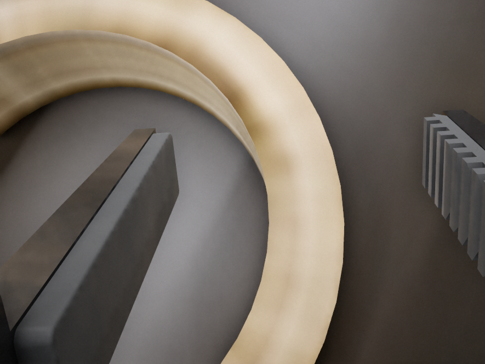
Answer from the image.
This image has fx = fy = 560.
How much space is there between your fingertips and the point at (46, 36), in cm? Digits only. 5.7
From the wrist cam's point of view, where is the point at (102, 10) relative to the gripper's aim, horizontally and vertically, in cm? 3.8 left; 2.3 up
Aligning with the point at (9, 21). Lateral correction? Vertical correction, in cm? 5.7 left; 2.1 up
